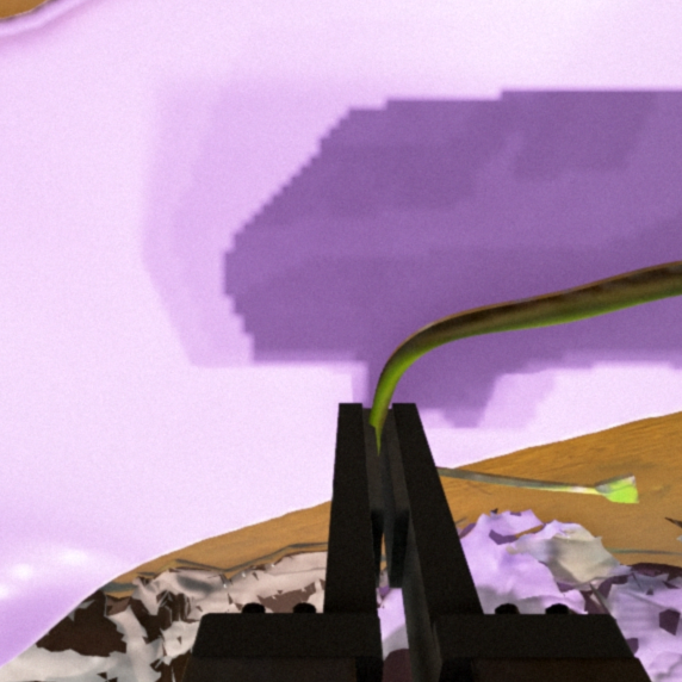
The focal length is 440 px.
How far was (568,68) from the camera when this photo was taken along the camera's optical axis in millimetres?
77

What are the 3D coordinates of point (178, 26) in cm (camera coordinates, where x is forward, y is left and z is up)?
(7.4, 2.7, 5.2)

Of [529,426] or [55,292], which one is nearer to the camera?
[55,292]

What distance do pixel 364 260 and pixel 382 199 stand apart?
0.016 metres

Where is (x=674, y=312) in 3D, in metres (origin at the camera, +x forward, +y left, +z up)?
(0.119, -0.090, 0.008)

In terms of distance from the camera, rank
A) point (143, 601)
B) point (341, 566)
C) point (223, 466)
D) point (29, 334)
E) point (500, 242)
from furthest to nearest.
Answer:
1. point (143, 601)
2. point (223, 466)
3. point (29, 334)
4. point (500, 242)
5. point (341, 566)

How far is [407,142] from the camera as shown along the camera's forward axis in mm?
87

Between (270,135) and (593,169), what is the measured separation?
2.58 inches

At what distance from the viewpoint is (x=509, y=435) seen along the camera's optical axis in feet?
0.531

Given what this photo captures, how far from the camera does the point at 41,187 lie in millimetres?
94

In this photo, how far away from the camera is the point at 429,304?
0.117m

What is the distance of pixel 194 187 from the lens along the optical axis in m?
0.094

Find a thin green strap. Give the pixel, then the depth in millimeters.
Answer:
[502, 312], 78 millimeters

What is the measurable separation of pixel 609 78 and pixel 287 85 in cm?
5.7

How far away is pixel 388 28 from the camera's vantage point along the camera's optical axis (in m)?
0.074

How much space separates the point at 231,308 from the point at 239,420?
53mm

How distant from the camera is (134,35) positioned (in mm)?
75

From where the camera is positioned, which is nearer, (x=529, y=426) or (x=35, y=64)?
(x=35, y=64)
